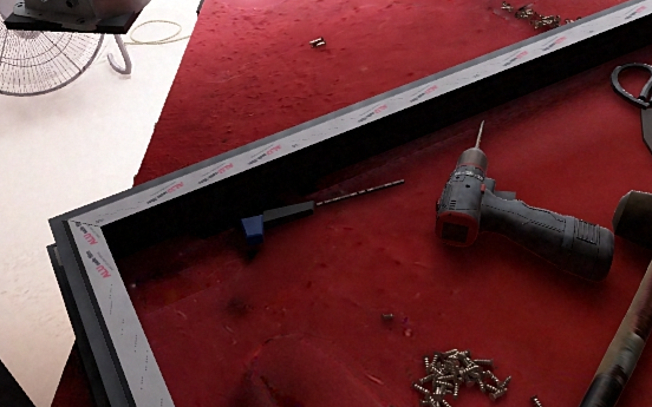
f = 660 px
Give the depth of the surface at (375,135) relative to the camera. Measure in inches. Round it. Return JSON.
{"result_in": 33}

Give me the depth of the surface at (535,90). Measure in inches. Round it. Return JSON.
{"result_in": 37}

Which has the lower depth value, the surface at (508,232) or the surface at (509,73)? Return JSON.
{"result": "surface at (508,232)"}

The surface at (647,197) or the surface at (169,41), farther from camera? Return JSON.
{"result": "surface at (169,41)"}

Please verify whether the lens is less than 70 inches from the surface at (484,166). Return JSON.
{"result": true}

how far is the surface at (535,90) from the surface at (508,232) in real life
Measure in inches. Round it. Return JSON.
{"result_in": 12}

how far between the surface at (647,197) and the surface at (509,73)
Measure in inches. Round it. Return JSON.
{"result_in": 11}

